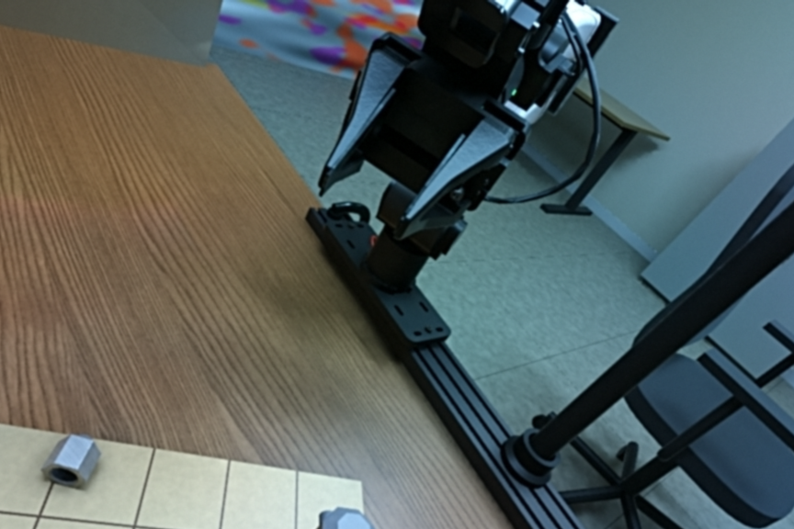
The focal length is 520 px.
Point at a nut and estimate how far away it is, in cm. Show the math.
Pixel: (61, 467)
Endpoints: (53, 449), (90, 472)
Size in the image = √((90 - 53)² + (472 - 449)²) = 44 px
True size ≈ 2.6 cm
Depth = focal length · true size / size in the image = 520 · 2.6 / 44 = 30.7 cm
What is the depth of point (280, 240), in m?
0.646
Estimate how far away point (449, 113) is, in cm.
28.5
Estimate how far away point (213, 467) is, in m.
0.357
